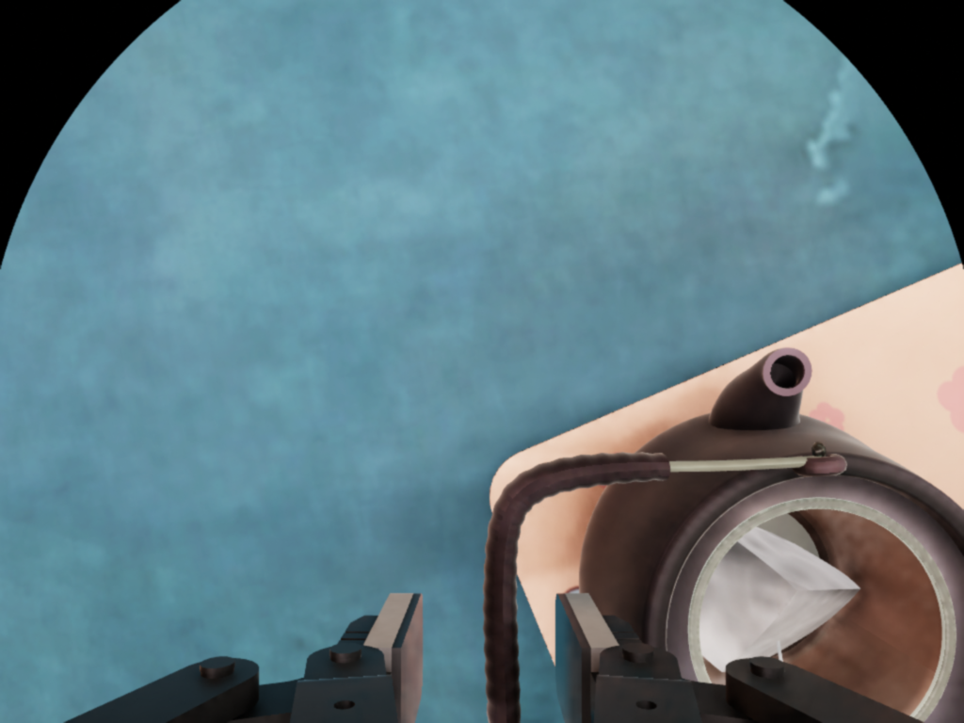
### how far till the fingertips are even with point [794, 351]
Approx. 1.3 centimetres

### Gripper-frame vertical error to point [554, 450]?
Up by 3.6 centimetres

### lateral/vertical alignment correction for point [794, 351]
Right by 7.0 centimetres / up by 6.3 centimetres

